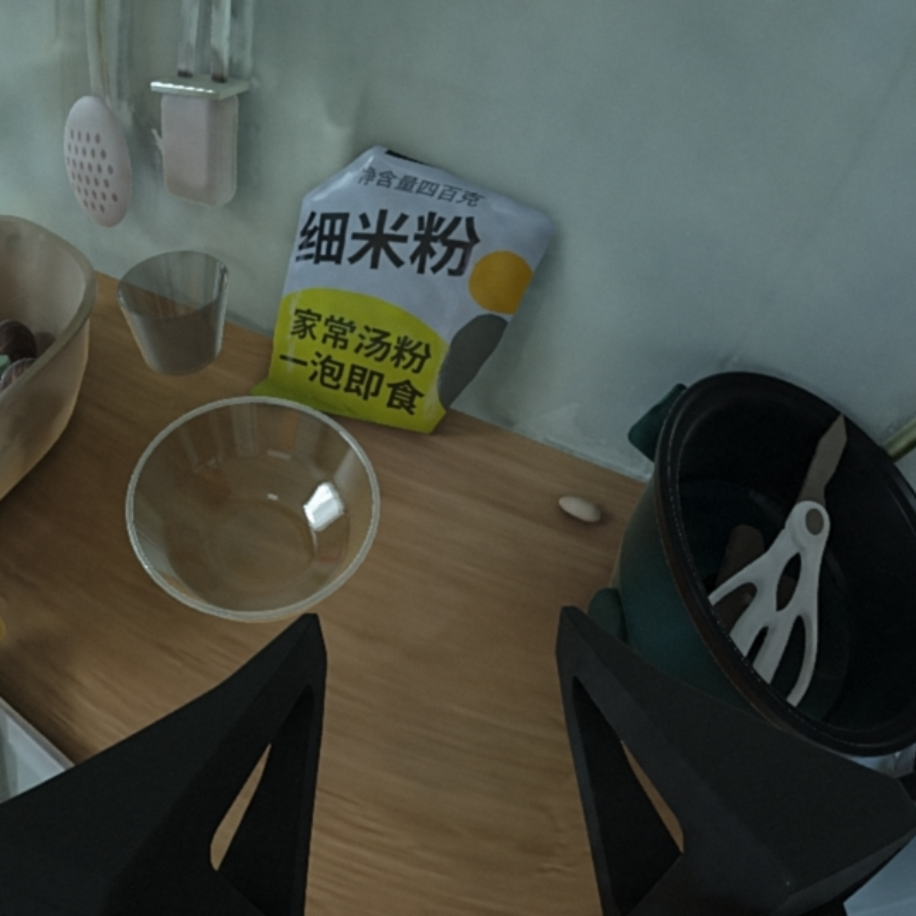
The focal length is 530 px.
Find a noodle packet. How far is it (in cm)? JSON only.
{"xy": [436, 283], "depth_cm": 28.3}
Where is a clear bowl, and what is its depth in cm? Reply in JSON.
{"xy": [228, 531], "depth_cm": 26.9}
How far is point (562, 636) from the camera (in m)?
0.099
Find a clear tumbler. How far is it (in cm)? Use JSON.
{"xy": [173, 322], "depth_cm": 29.3}
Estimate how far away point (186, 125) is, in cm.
24.2
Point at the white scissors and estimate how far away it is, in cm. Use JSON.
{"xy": [811, 506], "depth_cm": 24.1}
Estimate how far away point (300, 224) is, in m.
0.290
